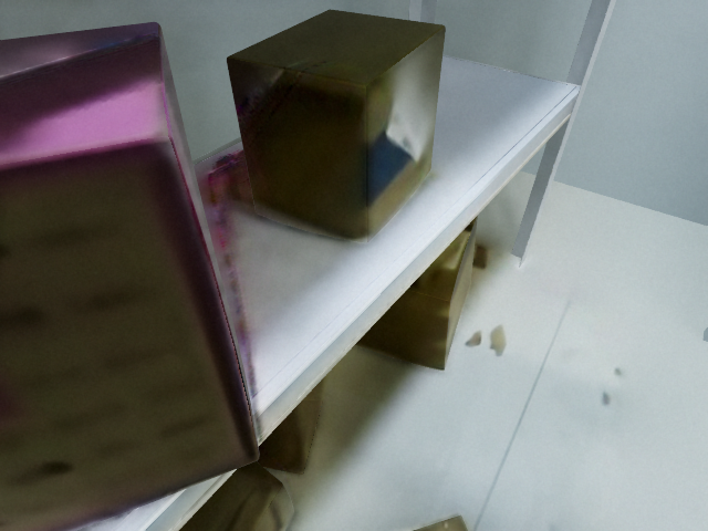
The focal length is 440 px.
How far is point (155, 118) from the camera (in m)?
0.161
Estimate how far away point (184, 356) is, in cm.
23.5
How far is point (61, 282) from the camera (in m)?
0.177
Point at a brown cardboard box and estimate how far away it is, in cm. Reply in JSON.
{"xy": [353, 142], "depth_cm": 41.5}
